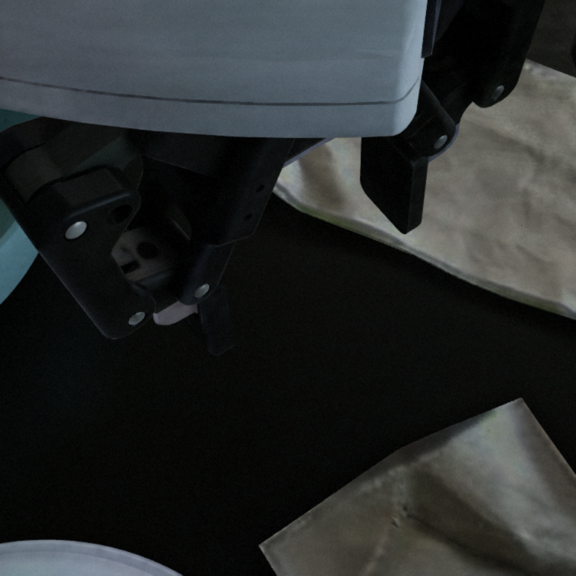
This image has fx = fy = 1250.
Estimate depth: the spot at (472,132). [millimetres] Format: JSON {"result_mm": 494}
Quick sanity check: the spot at (446,217) more than 1000 mm out from the camera? Format: JSON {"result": false}
Where along the depth axis is the spot at (184,105), counting from the camera? [millimetres] Format: JSON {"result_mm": 149}
